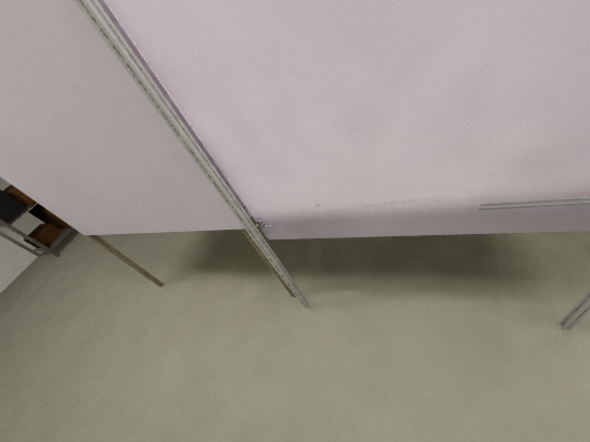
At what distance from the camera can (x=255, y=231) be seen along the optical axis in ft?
3.71

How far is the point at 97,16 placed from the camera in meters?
0.60

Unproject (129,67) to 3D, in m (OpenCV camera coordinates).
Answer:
(-0.416, -0.386, 0.683)

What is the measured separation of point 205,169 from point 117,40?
382 millimetres

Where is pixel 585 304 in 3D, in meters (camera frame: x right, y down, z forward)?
(1.073, 0.312, 0.946)

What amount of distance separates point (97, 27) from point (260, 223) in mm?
758

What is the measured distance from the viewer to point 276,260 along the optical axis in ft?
4.14

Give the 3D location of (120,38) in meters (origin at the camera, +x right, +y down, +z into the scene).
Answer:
(-0.413, -0.434, 0.645)

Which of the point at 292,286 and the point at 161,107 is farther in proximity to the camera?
the point at 292,286

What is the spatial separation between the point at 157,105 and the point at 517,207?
108.8 centimetres

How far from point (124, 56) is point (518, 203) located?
1.14 m

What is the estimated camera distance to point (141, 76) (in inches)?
27.09

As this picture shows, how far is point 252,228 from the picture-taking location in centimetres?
109.7

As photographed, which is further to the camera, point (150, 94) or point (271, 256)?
point (271, 256)

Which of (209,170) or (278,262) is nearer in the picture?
(209,170)

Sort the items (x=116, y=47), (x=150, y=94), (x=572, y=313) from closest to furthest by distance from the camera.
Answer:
(x=116, y=47) → (x=150, y=94) → (x=572, y=313)

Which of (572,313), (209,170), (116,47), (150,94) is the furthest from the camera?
(572,313)

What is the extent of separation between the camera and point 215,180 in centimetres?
91.8

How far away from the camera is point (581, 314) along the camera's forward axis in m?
1.00

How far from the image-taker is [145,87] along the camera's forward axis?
2.317 feet

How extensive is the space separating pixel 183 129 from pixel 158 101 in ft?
0.33

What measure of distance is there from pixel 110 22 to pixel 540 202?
1.21 m

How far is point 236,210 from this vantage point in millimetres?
1020
